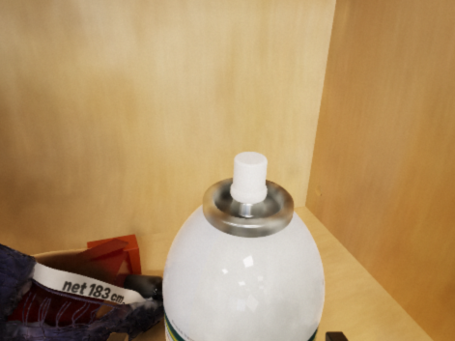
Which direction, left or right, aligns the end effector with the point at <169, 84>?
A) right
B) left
B
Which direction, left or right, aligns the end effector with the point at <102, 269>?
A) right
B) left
B
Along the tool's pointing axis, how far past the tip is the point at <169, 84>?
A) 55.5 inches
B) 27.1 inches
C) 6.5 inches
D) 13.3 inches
C
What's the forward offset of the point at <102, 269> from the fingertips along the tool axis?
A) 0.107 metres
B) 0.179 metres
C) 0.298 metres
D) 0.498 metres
A
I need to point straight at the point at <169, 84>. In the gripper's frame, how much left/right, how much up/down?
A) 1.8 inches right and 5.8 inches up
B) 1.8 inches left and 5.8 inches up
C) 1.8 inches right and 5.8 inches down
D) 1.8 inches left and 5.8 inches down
B
